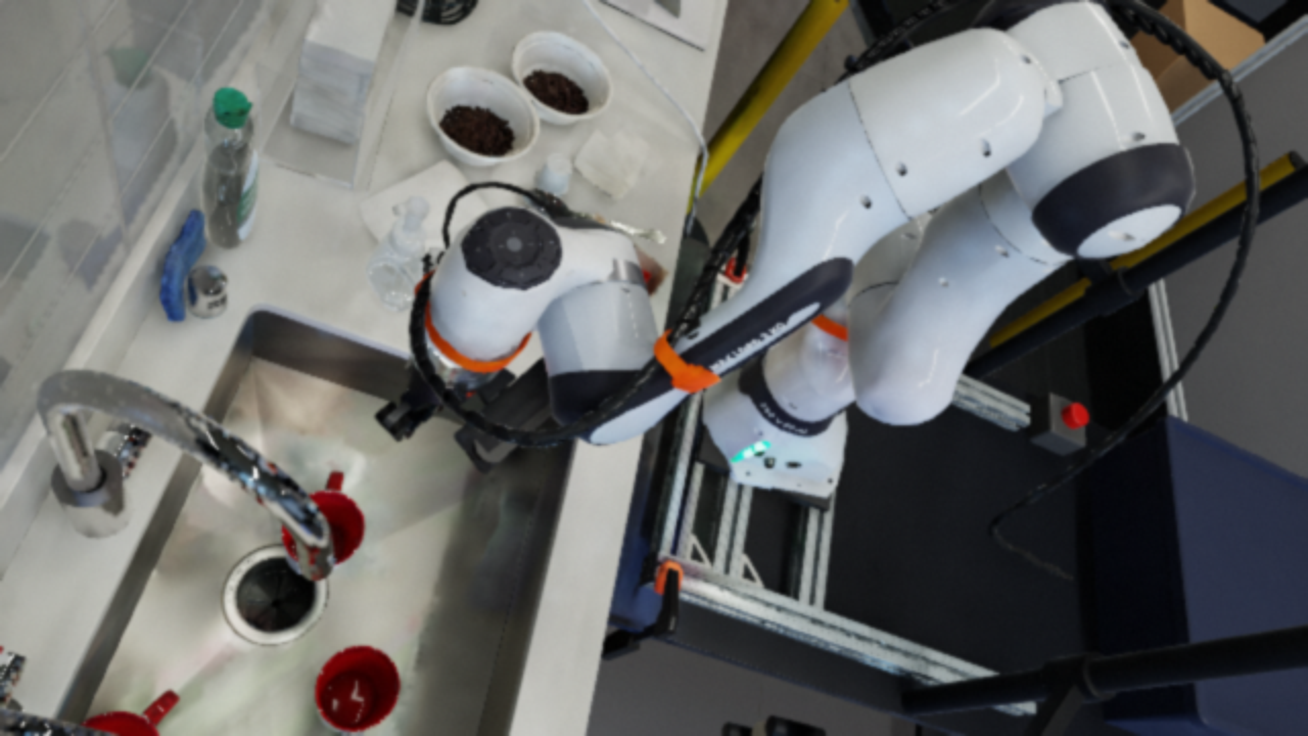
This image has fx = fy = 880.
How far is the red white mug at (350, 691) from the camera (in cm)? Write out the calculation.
True size ≈ 9.1 cm
Edge pixels: (314, 691), (398, 691)
Size in the image = 398 − 314 = 84 px
Distance = focal length × true size ÷ size in the image = 880 × 9.1 ÷ 84 = 95.3 cm
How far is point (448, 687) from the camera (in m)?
1.09
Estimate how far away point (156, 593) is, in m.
1.00
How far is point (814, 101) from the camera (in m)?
0.62
